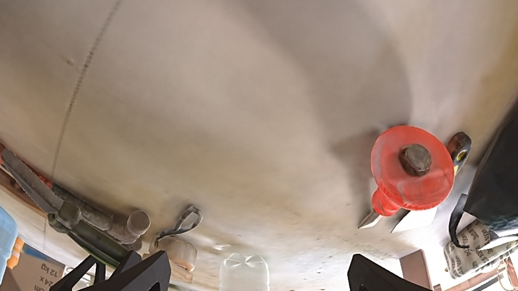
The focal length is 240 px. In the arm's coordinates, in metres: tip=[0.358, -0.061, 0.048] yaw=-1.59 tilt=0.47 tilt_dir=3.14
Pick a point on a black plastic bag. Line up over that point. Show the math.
Black plastic bag: pixel (490, 192)
Spot straight below the gripper: (260, 108)
Offset right in the picture ~ 0.281 m
Offset up in the picture ~ -0.063 m
Picture right, in the arm's axes = (cos(yaw), sin(yaw)) = (cos(-1.59), sin(-1.59)) = (-0.019, -1.000)
Picture up, in the arm's axes = (-sin(yaw), cos(yaw)) = (1.000, -0.019)
Move = offset right * picture right + offset up * picture up = 0.281 * (-0.019, -1.000) + (-0.063) * (1.000, -0.019) = (-0.068, -0.280) m
New position = tip + move = (0.358, -0.061) + (-0.068, -0.280) = (0.290, -0.341) m
Length of the move = sqrt((-0.068)**2 + (-0.280)**2) = 0.288 m
Lined up before the move (within 0.02 m)? 0.288 >= 0.02, so no
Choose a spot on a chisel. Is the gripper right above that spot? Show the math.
Chisel: pixel (412, 185)
Spot straight below the gripper: (260, 108)
Offset right in the picture ~ 0.116 m
Offset up in the picture ~ -0.023 m
Picture right, in the arm's axes = (cos(yaw), sin(yaw)) = (cos(-1.59), sin(-1.59)) = (-0.019, -1.000)
Picture up, in the arm's axes = (-sin(yaw), cos(yaw)) = (1.000, -0.019)
Move = offset right * picture right + offset up * picture up = 0.116 * (-0.019, -1.000) + (-0.023) * (1.000, -0.019) = (-0.025, -0.116) m
New position = tip + move = (0.358, -0.061) + (-0.025, -0.116) = (0.333, -0.177) m
Length of the move = sqrt((-0.025)**2 + (-0.116)**2) = 0.119 m
Lined up (within 0.02 m)? 0.119 >= 0.02, so no
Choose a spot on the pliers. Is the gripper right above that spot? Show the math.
Pliers: pixel (111, 250)
Spot straight below the gripper: (260, 108)
Offset right in the picture ~ -0.130 m
Offset up in the picture ~ -0.088 m
Picture right, in the arm's axes = (cos(yaw), sin(yaw)) = (cos(-1.59), sin(-1.59)) = (-0.019, -1.000)
Picture up, in the arm's axes = (-sin(yaw), cos(yaw)) = (1.000, -0.019)
Move = offset right * picture right + offset up * picture up = -0.130 * (-0.019, -1.000) + (-0.088) * (1.000, -0.019) = (-0.086, 0.132) m
New position = tip + move = (0.358, -0.061) + (-0.086, 0.132) = (0.272, 0.071) m
Length of the move = sqrt((-0.086)**2 + 0.132**2) = 0.158 m
Lined up (within 0.02 m)? 0.158 >= 0.02, so no
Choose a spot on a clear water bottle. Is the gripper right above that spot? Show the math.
Clear water bottle: pixel (249, 282)
Spot straight below the gripper: (260, 108)
Offset right in the picture ~ -0.007 m
Offset up in the picture ~ -0.268 m
Picture right, in the arm's axes = (cos(yaw), sin(yaw)) = (cos(-1.59), sin(-1.59)) = (-0.019, -1.000)
Picture up, in the arm's axes = (-sin(yaw), cos(yaw)) = (1.000, -0.019)
Move = offset right * picture right + offset up * picture up = -0.007 * (-0.019, -1.000) + (-0.268) * (1.000, -0.019) = (-0.268, 0.012) m
New position = tip + move = (0.358, -0.061) + (-0.268, 0.012) = (0.090, -0.049) m
Length of the move = sqrt((-0.268)**2 + 0.012**2) = 0.268 m
Lined up (within 0.02 m)? 0.268 >= 0.02, so no
